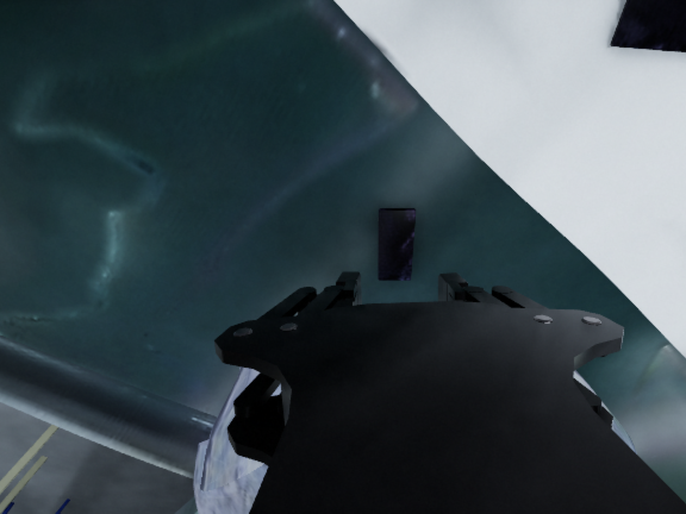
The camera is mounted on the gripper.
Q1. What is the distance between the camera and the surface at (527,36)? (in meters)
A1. approximately 0.103 m

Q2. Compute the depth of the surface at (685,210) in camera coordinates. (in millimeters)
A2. approximately 126 mm

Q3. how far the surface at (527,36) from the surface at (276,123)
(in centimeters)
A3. approximately 9.9 cm

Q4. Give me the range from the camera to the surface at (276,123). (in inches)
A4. approximately 5.1 in

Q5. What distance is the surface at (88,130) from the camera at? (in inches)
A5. approximately 5.6 in

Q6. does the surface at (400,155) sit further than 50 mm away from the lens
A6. yep

